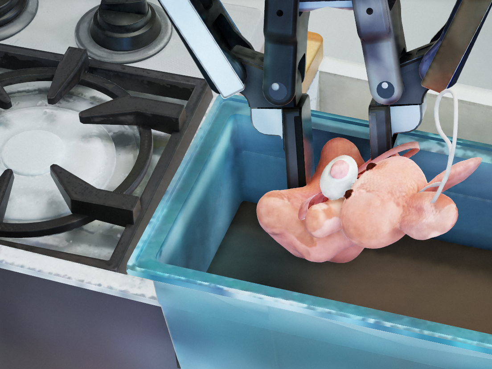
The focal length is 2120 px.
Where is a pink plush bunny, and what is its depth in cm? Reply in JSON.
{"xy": [342, 227], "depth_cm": 75.5}
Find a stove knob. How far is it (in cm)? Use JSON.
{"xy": [116, 32], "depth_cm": 107.9}
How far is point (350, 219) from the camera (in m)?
0.743
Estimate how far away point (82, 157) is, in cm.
102.3
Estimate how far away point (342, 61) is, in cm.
111.7
